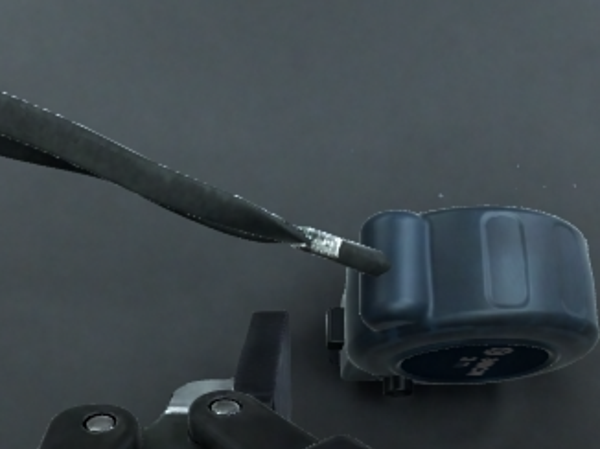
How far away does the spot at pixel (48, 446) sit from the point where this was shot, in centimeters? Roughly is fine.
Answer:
About 10 centimeters.
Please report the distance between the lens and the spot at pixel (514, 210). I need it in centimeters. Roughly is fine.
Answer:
15 centimeters or so.
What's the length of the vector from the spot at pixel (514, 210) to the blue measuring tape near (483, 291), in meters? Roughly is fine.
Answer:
approx 0.02 meters
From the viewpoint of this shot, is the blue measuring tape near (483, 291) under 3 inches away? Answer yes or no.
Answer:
no
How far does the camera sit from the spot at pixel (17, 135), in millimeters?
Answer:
Looks like 114 millimeters.
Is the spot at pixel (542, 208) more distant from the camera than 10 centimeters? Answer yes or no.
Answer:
yes
